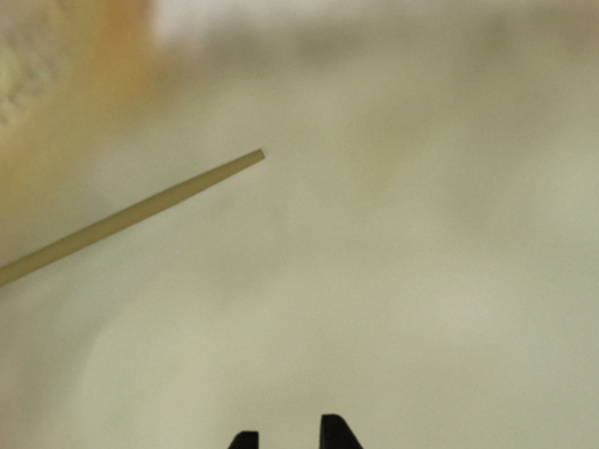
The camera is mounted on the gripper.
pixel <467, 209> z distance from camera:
14.9 centimeters.
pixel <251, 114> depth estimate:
13.4 centimeters.
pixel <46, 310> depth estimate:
16.0 centimeters.
